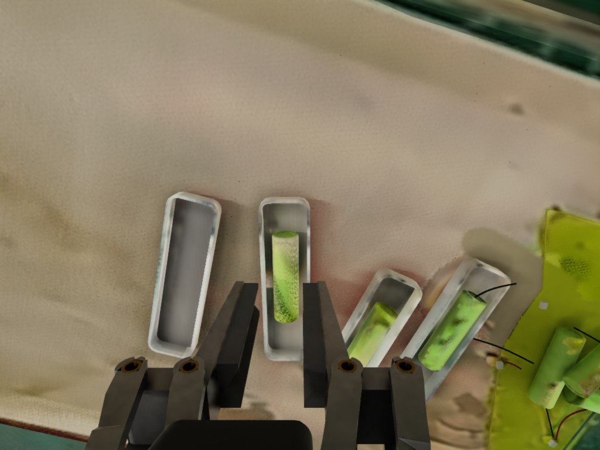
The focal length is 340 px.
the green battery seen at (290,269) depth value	18.9 cm
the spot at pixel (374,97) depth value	18.0 cm
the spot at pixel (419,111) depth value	18.1 cm
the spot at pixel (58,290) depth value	21.5 cm
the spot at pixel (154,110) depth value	18.2 cm
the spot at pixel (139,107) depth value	18.2 cm
